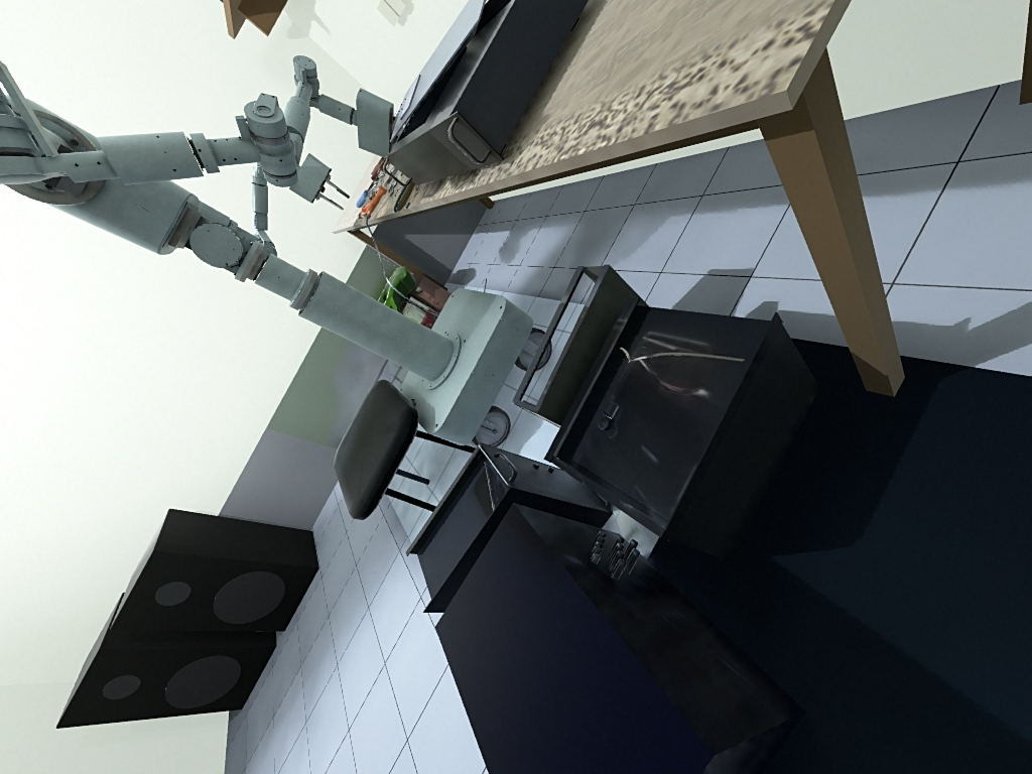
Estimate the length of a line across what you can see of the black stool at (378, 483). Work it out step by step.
Actual size: about 38.2 cm
Opposite edges: (355, 518), (418, 425)
Size in the image = sqrt((418 - 355)^2 + (518 - 425)^2) = 112 px
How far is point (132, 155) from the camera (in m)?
0.653
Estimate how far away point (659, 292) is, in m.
1.312
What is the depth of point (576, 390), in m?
1.002
